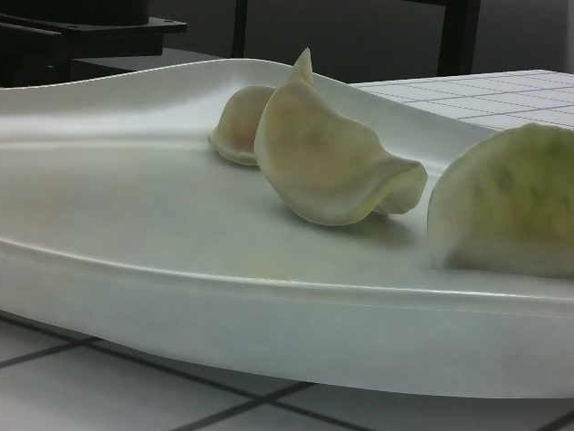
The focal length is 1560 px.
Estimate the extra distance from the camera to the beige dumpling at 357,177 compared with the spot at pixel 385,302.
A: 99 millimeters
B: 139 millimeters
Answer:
B: 139 millimeters
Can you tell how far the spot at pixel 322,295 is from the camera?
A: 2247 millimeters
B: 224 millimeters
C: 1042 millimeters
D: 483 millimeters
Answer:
B: 224 millimeters
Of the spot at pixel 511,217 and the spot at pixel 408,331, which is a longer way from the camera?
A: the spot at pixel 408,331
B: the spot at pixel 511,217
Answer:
B: the spot at pixel 511,217
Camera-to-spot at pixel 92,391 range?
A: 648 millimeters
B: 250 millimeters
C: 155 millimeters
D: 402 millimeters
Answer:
B: 250 millimeters
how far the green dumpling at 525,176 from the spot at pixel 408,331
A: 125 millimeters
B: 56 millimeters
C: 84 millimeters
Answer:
A: 125 millimeters
